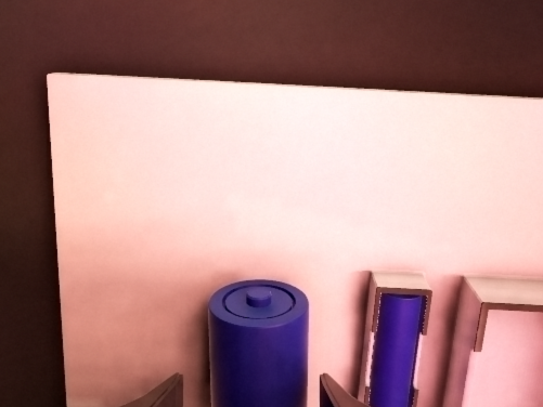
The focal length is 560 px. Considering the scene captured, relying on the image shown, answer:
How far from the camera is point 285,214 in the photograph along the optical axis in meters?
0.190

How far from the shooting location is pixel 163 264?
0.197 metres

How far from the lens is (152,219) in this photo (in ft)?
0.630

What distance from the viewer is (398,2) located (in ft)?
0.572

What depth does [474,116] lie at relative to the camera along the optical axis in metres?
0.178

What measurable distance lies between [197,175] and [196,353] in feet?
0.222

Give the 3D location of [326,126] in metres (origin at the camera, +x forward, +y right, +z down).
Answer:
(0.181, 0.018, -0.025)

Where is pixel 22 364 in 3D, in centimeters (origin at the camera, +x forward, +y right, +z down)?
(21.8, -9.6, 6.2)

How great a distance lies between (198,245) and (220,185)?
23 millimetres

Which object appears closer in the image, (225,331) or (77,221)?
(225,331)

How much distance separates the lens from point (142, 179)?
188 mm

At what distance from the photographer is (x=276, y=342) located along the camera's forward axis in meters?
0.170

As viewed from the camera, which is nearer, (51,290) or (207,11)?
(207,11)

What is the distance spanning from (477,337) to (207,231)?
3.73 inches

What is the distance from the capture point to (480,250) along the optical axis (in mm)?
192

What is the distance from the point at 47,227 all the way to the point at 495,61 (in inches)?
6.45
